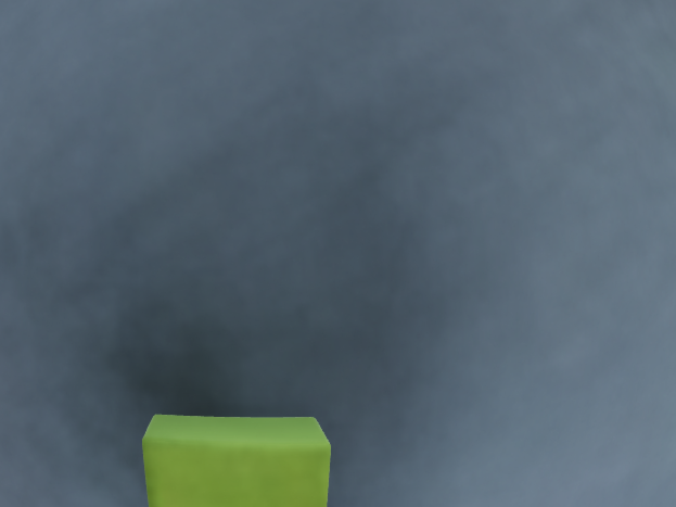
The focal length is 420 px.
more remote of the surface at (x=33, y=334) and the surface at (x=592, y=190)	The surface at (x=592, y=190)
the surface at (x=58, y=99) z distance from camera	11.0 cm
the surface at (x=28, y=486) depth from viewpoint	10.9 cm
